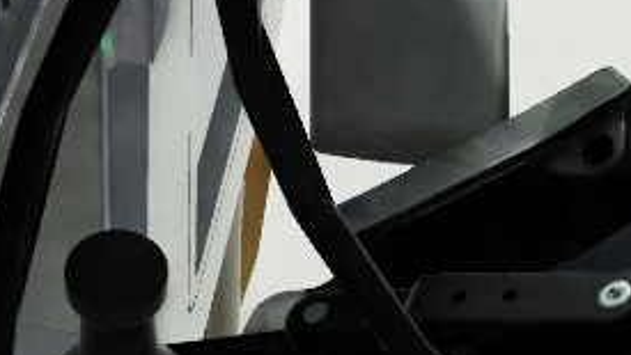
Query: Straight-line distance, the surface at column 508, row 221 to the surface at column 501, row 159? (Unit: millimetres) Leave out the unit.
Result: 15
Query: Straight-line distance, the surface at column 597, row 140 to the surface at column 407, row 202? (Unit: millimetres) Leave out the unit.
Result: 35
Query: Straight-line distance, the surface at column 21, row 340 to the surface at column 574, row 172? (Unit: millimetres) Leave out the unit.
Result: 178
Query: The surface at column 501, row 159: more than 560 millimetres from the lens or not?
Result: No.
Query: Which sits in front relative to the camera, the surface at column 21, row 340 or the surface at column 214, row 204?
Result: surface at column 21, row 340
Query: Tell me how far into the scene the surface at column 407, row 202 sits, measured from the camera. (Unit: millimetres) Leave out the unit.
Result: 313
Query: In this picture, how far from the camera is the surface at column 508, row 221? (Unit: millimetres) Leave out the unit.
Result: 321
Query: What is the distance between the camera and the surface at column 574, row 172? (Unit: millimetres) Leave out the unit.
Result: 306
